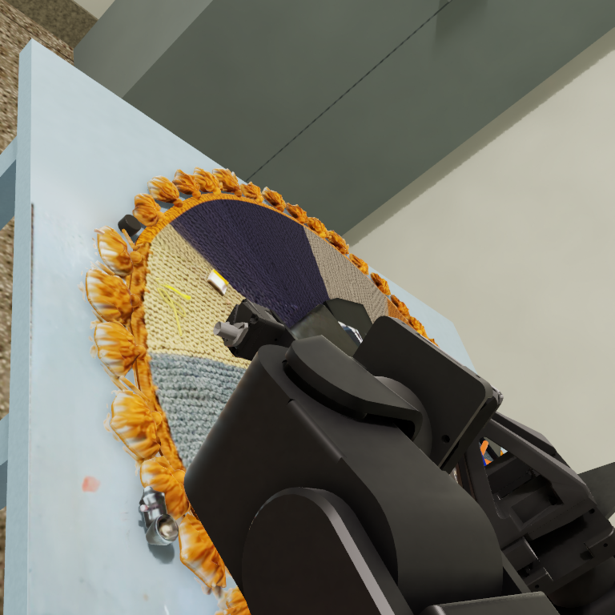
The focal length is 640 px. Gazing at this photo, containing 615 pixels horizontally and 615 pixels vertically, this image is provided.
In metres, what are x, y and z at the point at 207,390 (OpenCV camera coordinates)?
(-0.073, 0.061, 0.471)

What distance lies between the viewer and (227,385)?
494 mm

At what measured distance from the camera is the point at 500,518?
1.242 feet

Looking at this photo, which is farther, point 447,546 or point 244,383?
point 244,383

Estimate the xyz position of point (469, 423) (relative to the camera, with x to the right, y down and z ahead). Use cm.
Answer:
(7.4, 5.3, 29.5)

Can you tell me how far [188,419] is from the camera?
1.434 ft

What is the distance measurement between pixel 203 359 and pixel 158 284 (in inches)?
2.69

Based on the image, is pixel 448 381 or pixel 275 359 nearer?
pixel 275 359

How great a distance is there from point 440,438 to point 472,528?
9.7cm

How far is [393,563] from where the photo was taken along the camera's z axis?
168 millimetres

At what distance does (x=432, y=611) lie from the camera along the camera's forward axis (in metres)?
0.15

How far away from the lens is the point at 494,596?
201 millimetres

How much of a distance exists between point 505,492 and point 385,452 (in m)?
0.25

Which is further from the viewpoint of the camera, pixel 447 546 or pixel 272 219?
pixel 272 219

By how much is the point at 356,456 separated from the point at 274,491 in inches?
1.17

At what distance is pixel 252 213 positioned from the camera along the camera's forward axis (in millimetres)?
714

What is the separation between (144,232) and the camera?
52.8 centimetres

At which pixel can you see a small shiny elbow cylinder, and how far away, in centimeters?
[155,516], 36.0 centimeters
